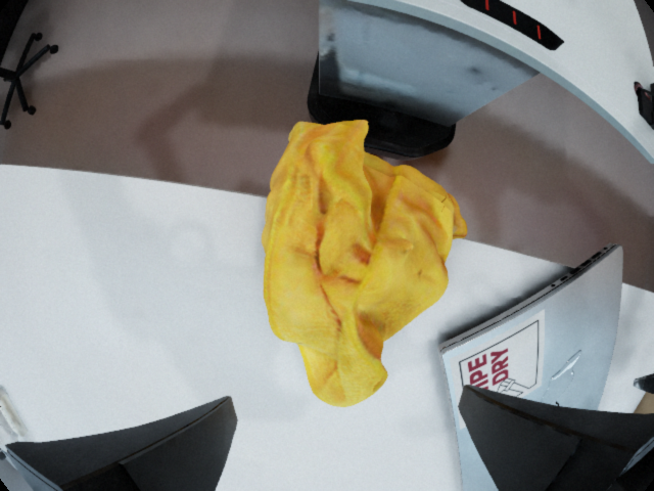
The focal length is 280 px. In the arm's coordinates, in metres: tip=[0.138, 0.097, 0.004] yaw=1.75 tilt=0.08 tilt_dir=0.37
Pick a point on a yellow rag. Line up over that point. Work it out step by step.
Yellow rag: pixel (342, 248)
Spot straight below the gripper: (344, 357)
Error right in the image ≈ -0.001 m
Error up in the image ≈ 0.055 m
Image right, in the arm's axes = (cos(yaw), sin(yaw)) = (cos(1.75), sin(1.75)) = (-0.178, 0.984)
Image up, in the arm's axes = (-sin(yaw), cos(yaw)) = (-0.984, -0.178)
Move = error right × image right + error up × image up = -0.001 × (-0.178, 0.984) + 0.055 × (-0.984, -0.178) = (-0.054, -0.011) m
New position = tip + move = (0.138, 0.097) + (-0.054, -0.011) = (0.084, 0.086) m
Length of the move = √((-0.054)² + (-0.011)²) = 0.055 m
Lined up to begin with (within 0.02 m)? 0.055 ≥ 0.02, so no
